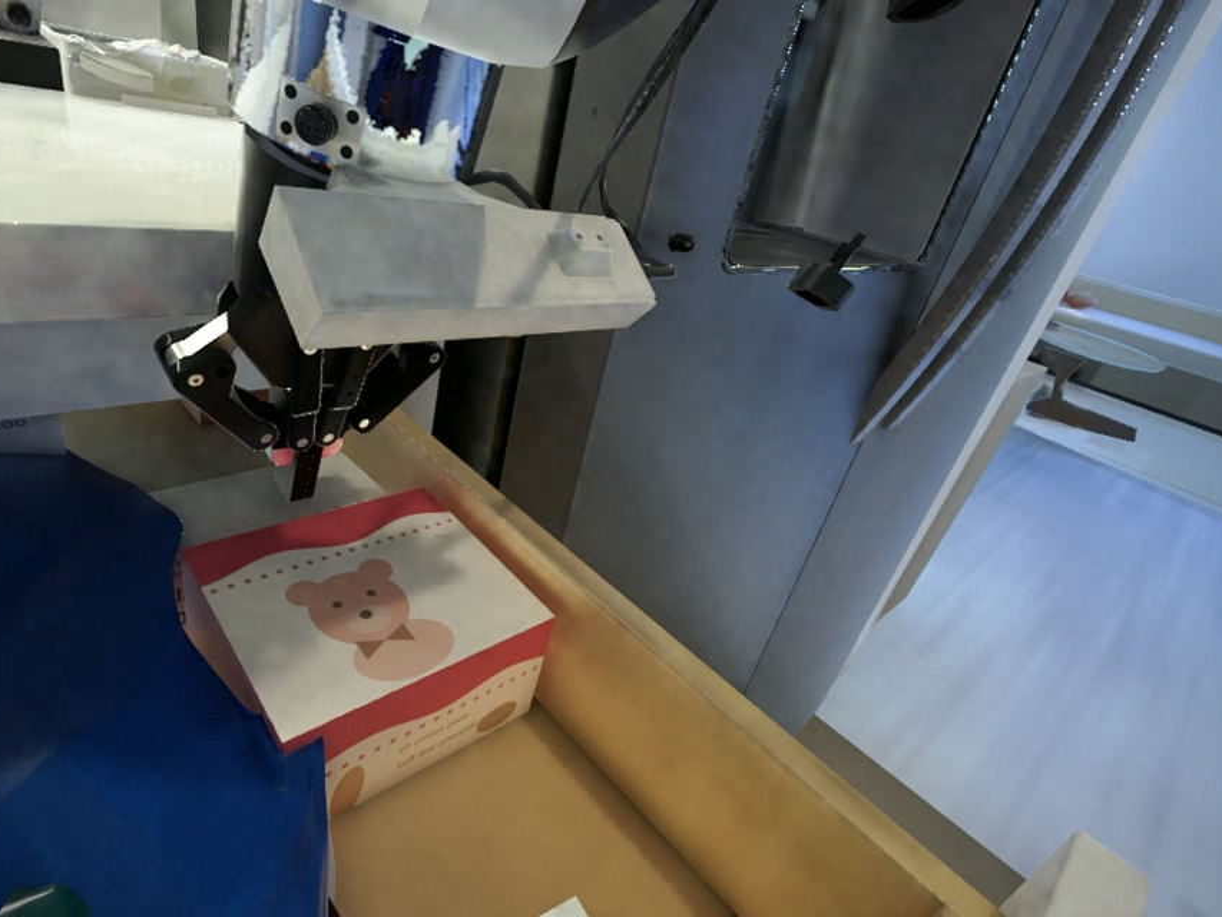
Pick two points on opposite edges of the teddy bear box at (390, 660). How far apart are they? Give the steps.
Physical size ≈ 13.2 cm
Edge pixels: (311, 515), (443, 757)
Size in the image = sqrt((443 - 311)^2 + (757 - 515)^2) = 276 px
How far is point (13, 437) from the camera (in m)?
0.341
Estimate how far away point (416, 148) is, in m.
0.213
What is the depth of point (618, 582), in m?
0.493
